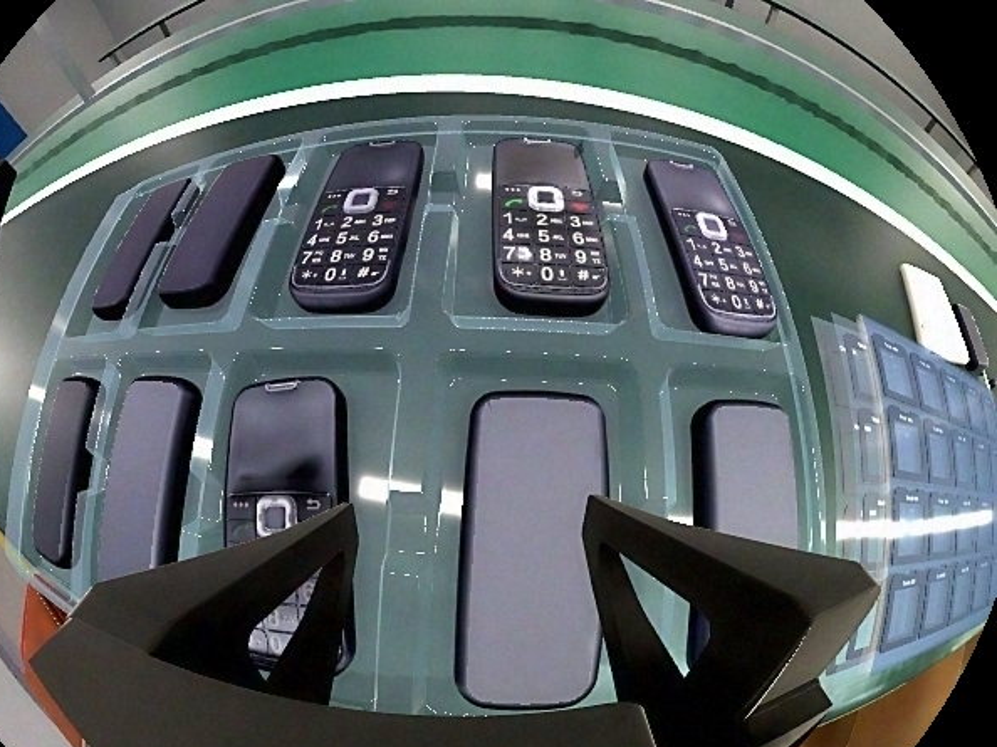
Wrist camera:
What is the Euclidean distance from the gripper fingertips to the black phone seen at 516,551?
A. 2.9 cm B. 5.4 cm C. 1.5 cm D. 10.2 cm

A.

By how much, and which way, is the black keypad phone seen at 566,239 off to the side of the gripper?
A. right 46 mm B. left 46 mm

A.

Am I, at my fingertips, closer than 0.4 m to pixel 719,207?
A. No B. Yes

B.

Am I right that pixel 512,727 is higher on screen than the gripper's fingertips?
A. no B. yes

A.

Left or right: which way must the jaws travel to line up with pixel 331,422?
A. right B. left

B.

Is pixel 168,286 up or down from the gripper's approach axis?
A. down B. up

B.

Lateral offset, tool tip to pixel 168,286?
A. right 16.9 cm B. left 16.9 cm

B.

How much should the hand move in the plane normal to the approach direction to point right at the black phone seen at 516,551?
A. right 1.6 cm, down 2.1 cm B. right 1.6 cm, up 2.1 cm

A.

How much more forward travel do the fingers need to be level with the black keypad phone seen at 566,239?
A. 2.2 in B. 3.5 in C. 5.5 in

B.

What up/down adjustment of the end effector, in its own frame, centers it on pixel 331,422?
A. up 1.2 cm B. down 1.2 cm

A.

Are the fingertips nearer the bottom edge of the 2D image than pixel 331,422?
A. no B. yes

B.

